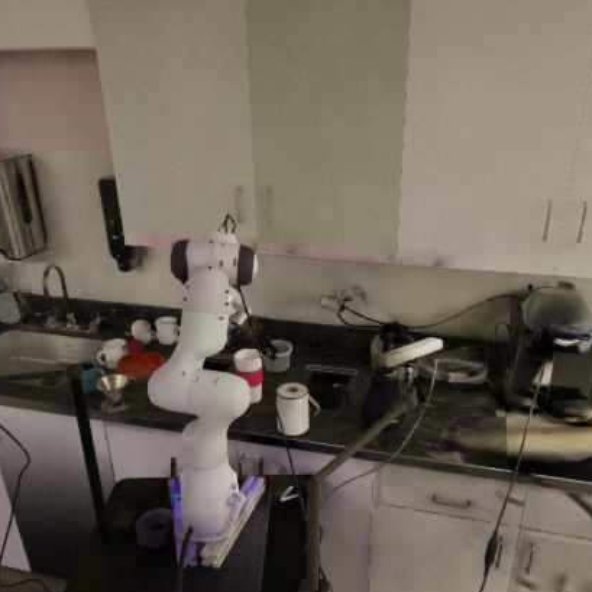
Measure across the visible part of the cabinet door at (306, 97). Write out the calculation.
Actual span ≈ 43.0 cm
Opposite edges: (248, 97), (406, 97)
Span in pixels = 406 - 248 = 158 px
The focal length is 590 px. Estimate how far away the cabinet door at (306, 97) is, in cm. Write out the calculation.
Depth = focal length * actual span / span in pixels = 590 * 43.0 / 158 = 160.6 cm
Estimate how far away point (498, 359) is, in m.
1.99
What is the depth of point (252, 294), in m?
2.25
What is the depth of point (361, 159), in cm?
160.7
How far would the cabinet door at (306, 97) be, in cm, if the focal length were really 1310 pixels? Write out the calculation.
Depth = focal length * actual span / span in pixels = 1310 * 43.0 / 158 = 356.5 cm
